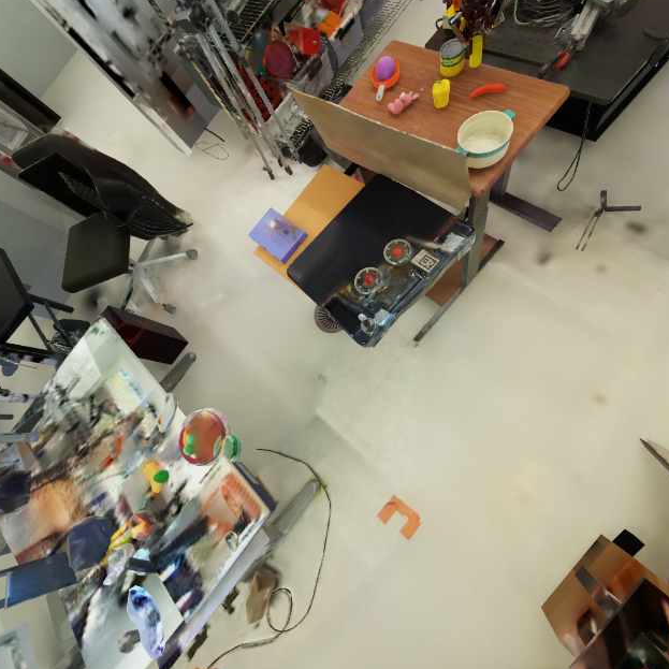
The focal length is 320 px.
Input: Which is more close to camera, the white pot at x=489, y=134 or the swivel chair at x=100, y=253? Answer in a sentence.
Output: The white pot is nearer the lens.
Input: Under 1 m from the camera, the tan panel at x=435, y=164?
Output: Yep
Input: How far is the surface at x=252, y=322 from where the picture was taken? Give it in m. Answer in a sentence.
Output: It's 1.90 m away.
